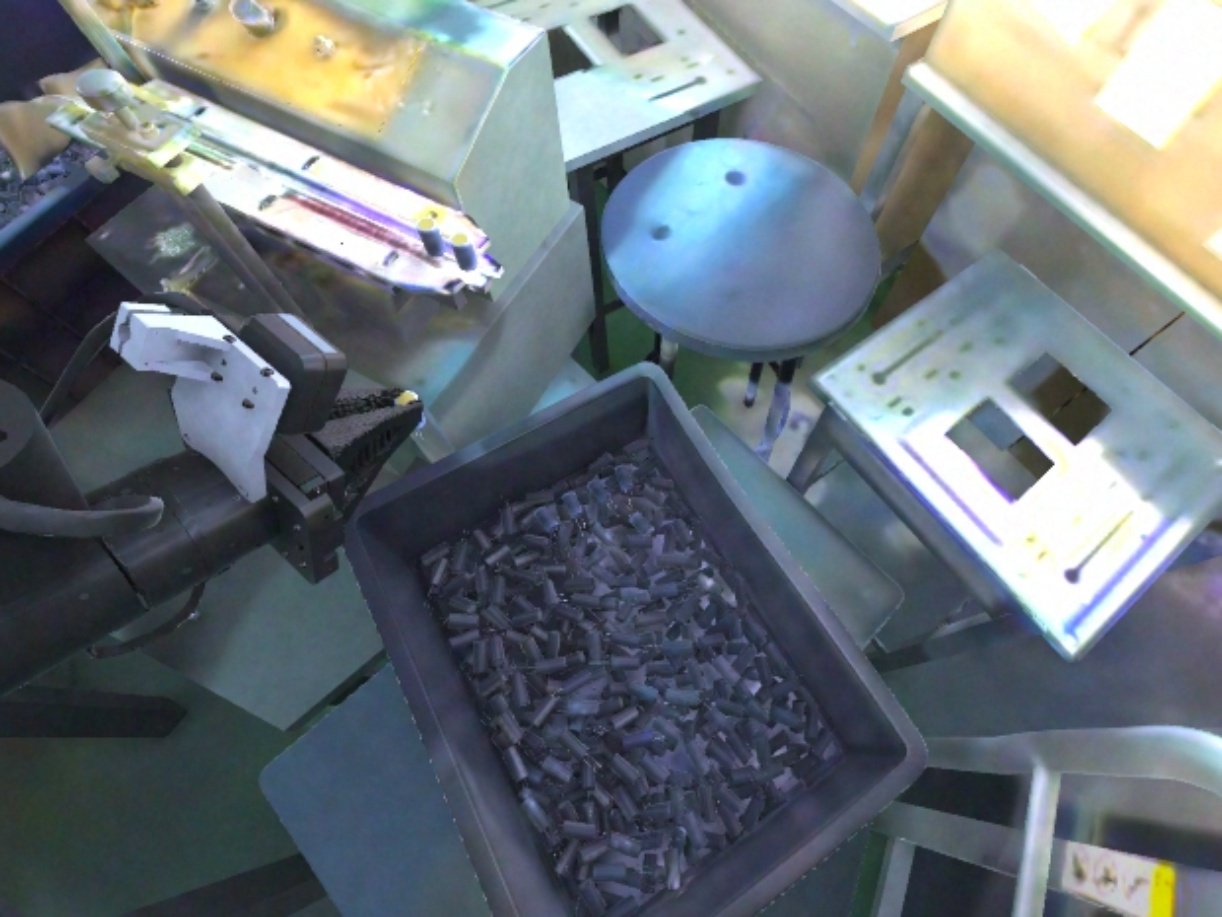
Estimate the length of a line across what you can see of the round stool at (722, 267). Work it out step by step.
True span ≈ 32.4 cm
Endpoints: (611, 196), (835, 339)
Span in pixels = √((835 − 611)² + (339 − 196)²) = 266 px
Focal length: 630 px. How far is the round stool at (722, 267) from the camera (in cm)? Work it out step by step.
Distance = focal length × true span ÷ span in pixels = 630 × 32.4 ÷ 266 = 76.7 cm
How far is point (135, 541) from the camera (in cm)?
25.6
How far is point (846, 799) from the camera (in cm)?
46.9
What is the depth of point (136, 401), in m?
0.693
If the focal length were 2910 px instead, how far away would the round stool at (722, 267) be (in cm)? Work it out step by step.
Distance = focal length × true span ÷ span in pixels = 2910 × 32.4 ÷ 266 = 354.5 cm
